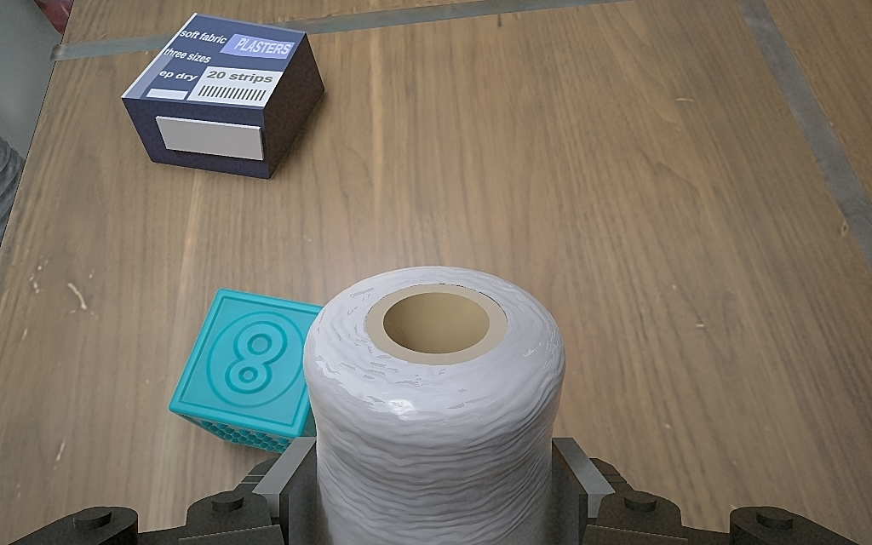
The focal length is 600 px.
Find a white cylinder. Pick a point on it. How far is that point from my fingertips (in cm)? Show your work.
Where the fingertips would meet: at (434, 486), depth ≈ 13.6 cm
White cylinder: at (428, 343), depth ≈ 12.3 cm
Ahead = object depth − fingertip depth = 12.3 − 13.6 = -1.3 cm
Right of the fingertips ≈ -0.1 cm
Down from the fingertips ≈ -3.4 cm
Straight-line distance = √(ahead² + right² + down²) = √((-1.3)² + (-0.1)² + (-3.4)²) = 3.6 cm
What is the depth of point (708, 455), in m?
0.261
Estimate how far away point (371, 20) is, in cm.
40.5
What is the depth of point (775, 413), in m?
0.267
